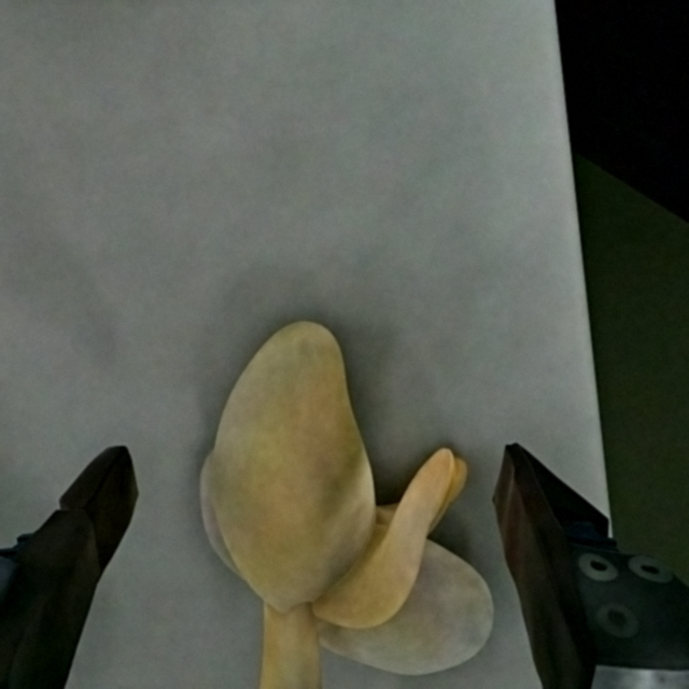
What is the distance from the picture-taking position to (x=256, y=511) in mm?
167

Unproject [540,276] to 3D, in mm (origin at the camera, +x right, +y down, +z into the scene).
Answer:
(51, -18, 184)

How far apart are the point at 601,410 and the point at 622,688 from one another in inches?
31.74

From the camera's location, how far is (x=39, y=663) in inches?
4.57

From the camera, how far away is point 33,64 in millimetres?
163

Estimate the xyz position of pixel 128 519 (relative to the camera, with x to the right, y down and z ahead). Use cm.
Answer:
(-4.8, 3.9, 15.8)

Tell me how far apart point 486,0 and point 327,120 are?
0.044m

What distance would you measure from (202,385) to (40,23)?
97 millimetres

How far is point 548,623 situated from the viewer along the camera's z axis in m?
0.121

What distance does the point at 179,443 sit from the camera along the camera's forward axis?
0.679 ft

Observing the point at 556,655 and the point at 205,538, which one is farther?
the point at 205,538

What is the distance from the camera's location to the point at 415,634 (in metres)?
0.185

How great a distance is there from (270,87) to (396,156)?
0.034m

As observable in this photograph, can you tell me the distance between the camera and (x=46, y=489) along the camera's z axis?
215 mm

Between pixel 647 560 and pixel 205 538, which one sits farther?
pixel 205 538

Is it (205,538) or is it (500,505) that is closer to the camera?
(500,505)

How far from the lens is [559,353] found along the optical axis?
193 millimetres
